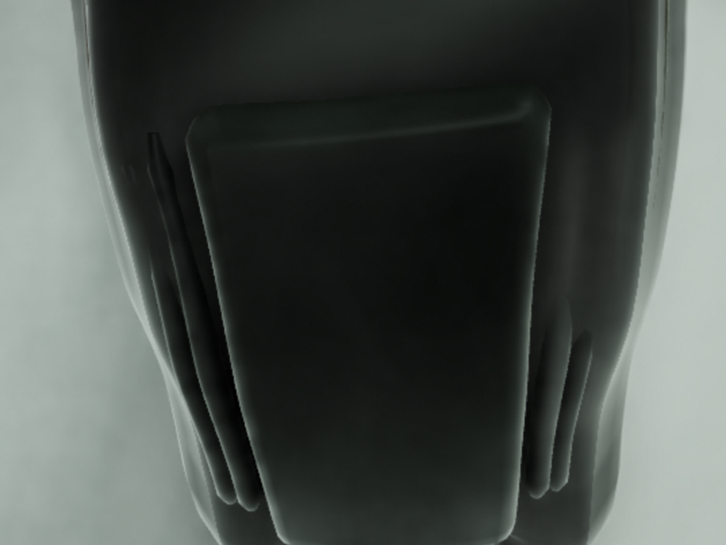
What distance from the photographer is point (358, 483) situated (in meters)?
0.08

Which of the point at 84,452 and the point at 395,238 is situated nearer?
the point at 395,238

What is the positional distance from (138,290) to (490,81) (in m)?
0.03

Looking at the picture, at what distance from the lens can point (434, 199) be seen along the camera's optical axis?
0.06 m

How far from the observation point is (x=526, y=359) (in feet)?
0.23

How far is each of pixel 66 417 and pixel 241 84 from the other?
84 millimetres

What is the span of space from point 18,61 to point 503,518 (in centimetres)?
11.6

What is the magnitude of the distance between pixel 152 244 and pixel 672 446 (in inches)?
3.24

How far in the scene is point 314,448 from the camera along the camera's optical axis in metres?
0.07

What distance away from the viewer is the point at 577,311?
0.07 meters

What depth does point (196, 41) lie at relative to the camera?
2.33 inches

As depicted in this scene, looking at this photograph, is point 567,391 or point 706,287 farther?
point 706,287

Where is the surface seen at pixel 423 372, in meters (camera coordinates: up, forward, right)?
(-0.007, 0.067, 0.004)

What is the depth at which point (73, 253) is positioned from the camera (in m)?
0.14

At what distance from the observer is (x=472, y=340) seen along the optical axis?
0.07 meters

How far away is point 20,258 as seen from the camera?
0.14 meters

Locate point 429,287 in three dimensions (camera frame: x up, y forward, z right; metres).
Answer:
(-0.001, 0.063, 0.004)

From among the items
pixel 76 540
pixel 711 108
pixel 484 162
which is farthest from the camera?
pixel 711 108

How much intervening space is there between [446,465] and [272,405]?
15 mm

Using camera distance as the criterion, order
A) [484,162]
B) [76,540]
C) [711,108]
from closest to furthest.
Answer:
[484,162]
[76,540]
[711,108]

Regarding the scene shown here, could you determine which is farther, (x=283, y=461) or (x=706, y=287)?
(x=706, y=287)

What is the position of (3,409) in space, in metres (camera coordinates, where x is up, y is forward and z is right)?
(-0.018, 0.132, -0.049)
